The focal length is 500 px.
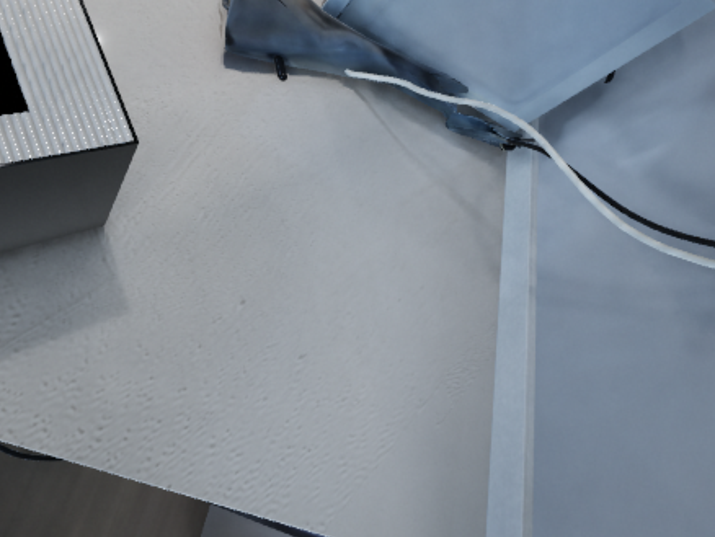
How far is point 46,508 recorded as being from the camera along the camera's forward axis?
3.295 feet

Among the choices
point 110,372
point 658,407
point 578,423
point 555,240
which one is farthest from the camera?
point 555,240

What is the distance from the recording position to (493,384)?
0.61m

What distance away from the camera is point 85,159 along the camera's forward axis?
0.27 m

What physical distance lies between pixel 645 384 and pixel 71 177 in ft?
1.61

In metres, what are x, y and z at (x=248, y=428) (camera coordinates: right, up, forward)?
(-0.096, -0.132, 0.433)

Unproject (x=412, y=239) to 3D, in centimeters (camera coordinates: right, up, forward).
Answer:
(5.9, 4.0, 59.8)

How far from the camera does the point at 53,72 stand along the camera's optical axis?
0.26 meters

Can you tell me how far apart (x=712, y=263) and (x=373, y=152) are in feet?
1.11

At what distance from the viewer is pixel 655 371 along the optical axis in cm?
48.0

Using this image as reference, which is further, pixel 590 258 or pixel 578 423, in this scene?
pixel 590 258

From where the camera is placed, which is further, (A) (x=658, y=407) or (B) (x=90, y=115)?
(A) (x=658, y=407)

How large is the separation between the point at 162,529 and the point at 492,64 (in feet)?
3.72

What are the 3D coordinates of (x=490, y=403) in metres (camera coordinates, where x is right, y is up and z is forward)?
(0.141, -0.143, 0.596)

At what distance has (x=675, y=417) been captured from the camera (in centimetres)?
45.5

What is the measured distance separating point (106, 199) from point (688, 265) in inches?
19.78

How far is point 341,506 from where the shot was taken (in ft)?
1.52

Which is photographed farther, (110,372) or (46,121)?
(110,372)

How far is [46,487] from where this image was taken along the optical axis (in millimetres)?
1011

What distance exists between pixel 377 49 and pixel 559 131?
0.915ft

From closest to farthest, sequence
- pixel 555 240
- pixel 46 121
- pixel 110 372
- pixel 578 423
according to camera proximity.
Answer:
pixel 46 121
pixel 110 372
pixel 578 423
pixel 555 240

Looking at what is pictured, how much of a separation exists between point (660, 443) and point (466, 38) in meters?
0.45

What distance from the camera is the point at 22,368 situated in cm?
34.7
